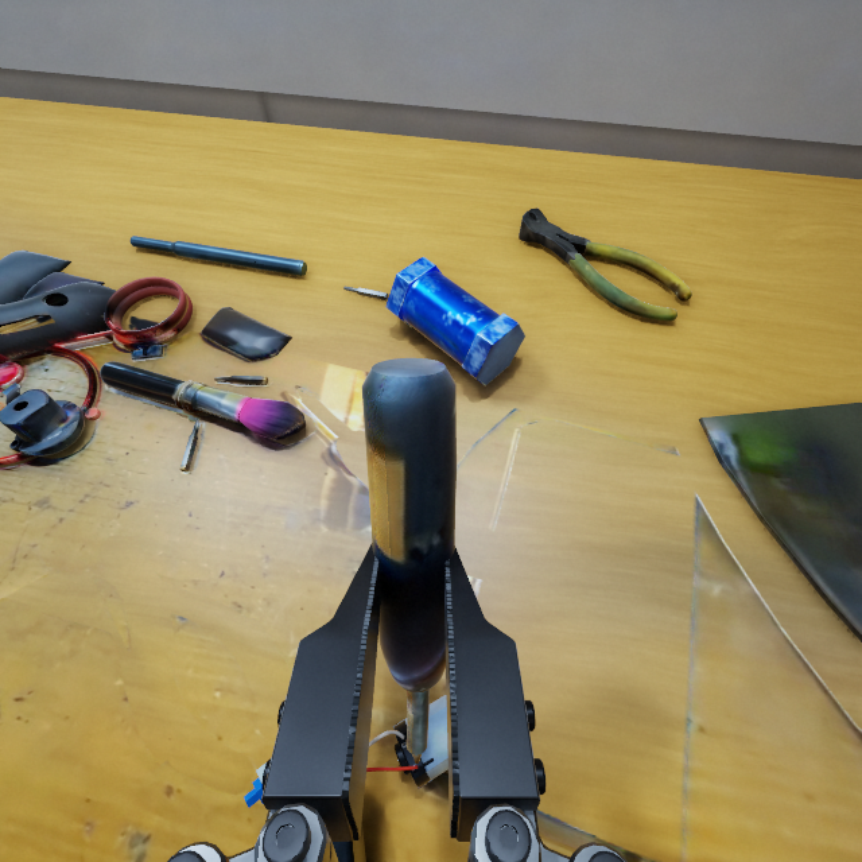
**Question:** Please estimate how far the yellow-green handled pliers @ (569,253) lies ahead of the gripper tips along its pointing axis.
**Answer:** 213 millimetres

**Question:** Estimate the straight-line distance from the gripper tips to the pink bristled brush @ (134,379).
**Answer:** 194 millimetres

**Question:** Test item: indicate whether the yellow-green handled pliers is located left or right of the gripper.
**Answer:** right

